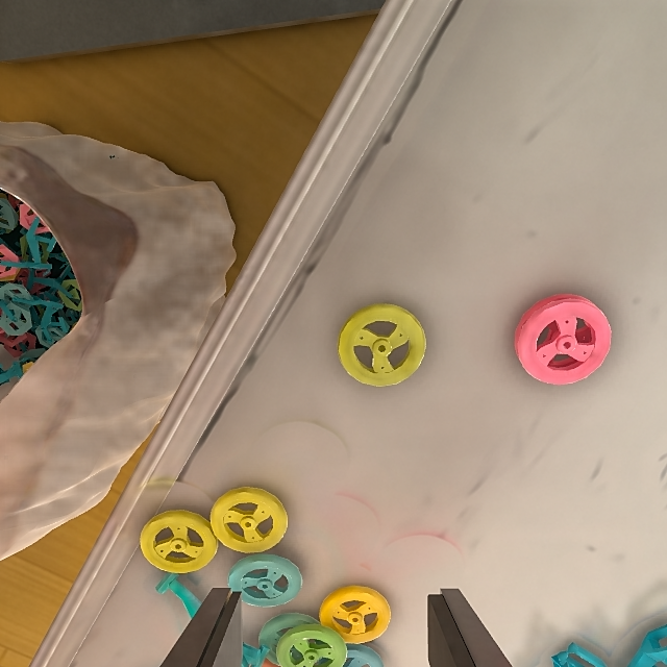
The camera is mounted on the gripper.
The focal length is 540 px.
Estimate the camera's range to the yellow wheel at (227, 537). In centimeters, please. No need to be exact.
21
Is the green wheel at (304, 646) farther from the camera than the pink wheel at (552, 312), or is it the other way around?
green wheel
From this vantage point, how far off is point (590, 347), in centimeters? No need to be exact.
18
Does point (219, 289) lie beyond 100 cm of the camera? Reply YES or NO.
NO
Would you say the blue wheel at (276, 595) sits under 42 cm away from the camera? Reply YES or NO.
YES
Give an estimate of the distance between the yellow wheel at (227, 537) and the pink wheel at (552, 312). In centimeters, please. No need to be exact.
15
